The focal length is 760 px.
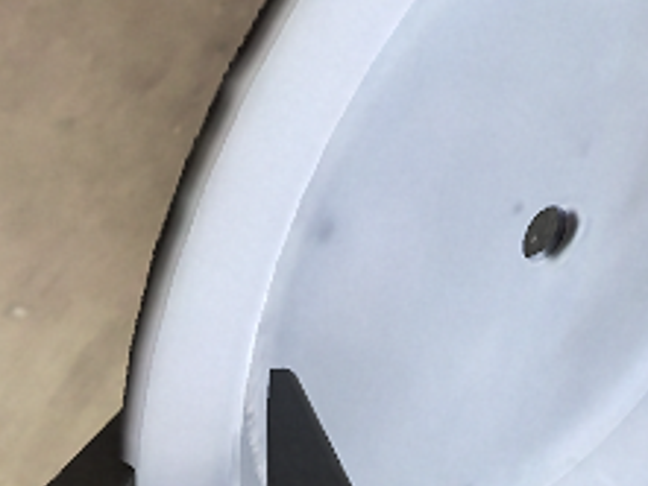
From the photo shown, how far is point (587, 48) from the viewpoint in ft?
0.416

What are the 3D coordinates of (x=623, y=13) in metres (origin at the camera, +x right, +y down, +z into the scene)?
(0.050, -0.039, 0.128)

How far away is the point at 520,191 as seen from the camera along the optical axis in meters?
0.132

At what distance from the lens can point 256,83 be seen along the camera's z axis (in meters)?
0.062

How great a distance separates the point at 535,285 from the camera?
0.147 m

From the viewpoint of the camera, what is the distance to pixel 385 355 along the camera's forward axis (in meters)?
0.131

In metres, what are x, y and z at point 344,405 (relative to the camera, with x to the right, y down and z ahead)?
(0.003, 0.027, 0.130)

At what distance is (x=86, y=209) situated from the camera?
15.6 cm

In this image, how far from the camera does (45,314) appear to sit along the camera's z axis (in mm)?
162

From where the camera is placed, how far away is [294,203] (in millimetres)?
70

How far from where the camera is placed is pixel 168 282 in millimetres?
66
